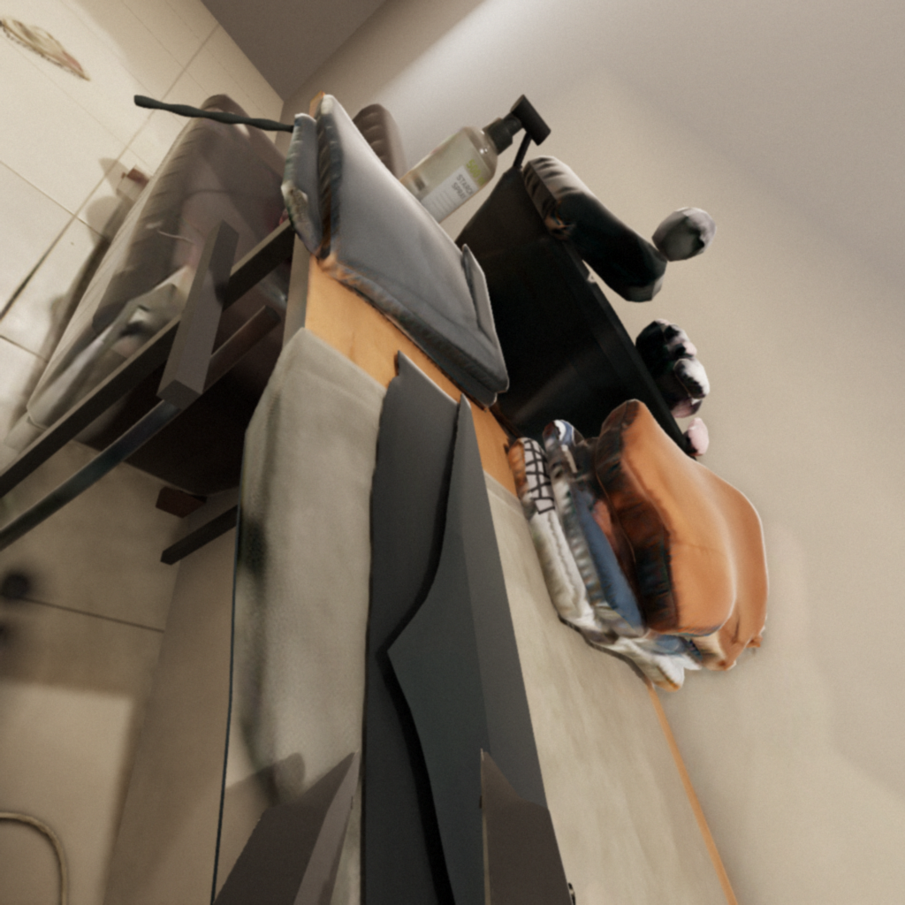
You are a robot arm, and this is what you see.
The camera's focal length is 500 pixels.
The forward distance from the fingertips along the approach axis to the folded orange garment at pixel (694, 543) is 22.6 cm.
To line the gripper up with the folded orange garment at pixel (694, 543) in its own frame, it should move 18.3 cm right and 2.6 cm up.
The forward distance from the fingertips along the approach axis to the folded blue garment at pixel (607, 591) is 22.3 cm.
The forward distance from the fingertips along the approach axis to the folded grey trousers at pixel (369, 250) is 19.1 cm.
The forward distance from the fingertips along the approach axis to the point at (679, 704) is 35.8 cm.
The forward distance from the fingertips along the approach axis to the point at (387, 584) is 7.9 cm.
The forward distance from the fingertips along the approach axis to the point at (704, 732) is 33.7 cm.
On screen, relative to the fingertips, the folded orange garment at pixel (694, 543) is higher.
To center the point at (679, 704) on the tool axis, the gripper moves 22.9 cm right and 14.7 cm down.
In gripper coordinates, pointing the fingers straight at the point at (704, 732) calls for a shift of 24.3 cm right and 16.2 cm down.
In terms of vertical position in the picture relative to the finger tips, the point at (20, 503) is further up.
